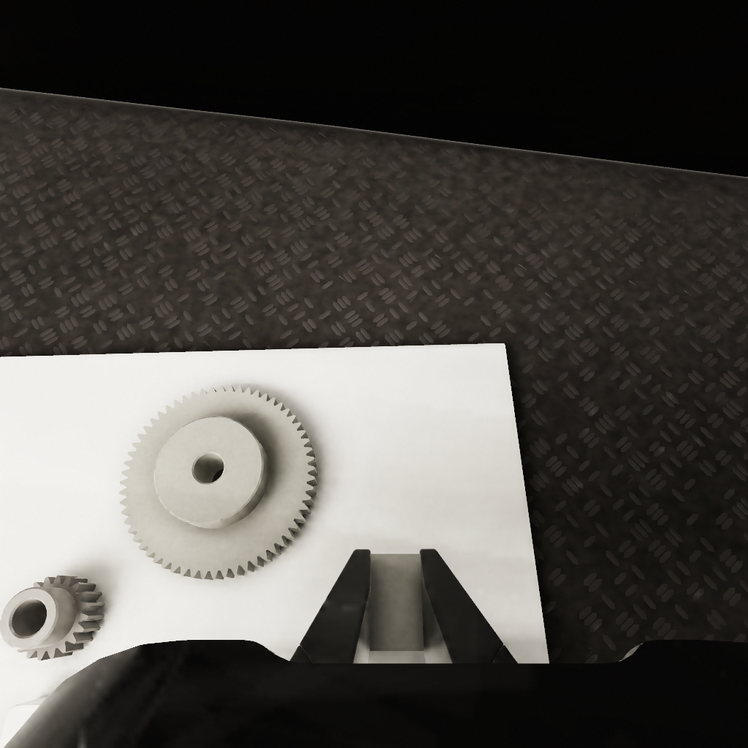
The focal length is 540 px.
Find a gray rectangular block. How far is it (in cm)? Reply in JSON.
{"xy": [405, 630], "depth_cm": 12.3}
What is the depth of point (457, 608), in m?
0.110
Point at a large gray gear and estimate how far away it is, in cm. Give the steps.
Position in the image: (248, 491)
Edge pixels: (124, 523), (311, 445)
Size in the image = √((311 - 124)² + (523 - 445)²) = 203 px
Physical size ≈ 6.3 cm
Distance = focal length × physical size / size in the image = 540 × 6.3 / 203 = 16.8 cm
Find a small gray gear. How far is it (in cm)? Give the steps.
Position in the image: (72, 610)
Edge pixels: (45, 577), (59, 657)
Size in the image = √((59 - 45)² + (657 - 577)²) = 81 px
Physical size ≈ 2.3 cm
Distance = focal length × physical size / size in the image = 540 × 2.3 / 81 = 15.3 cm
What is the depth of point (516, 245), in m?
0.228
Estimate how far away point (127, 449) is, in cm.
18.8
